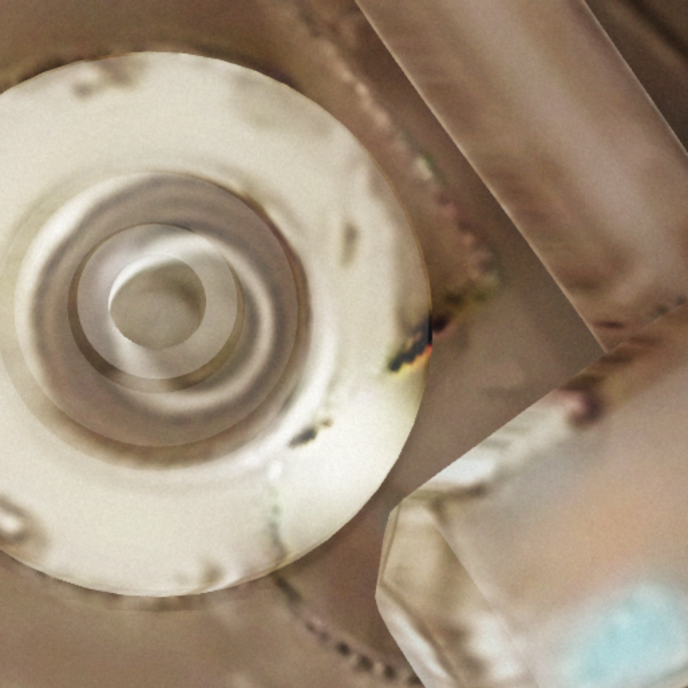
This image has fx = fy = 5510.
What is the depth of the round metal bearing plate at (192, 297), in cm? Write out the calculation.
Physical span ≈ 6.4 cm
Edge pixels: (153, 52), (153, 596)
Span in the image = 596 - 52 = 544 px
Distance = focal length × physical span / span in the image = 5510 × 6.4 / 544 = 64.8 cm
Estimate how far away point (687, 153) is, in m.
0.62
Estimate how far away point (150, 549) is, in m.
0.62
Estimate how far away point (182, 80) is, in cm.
63.1
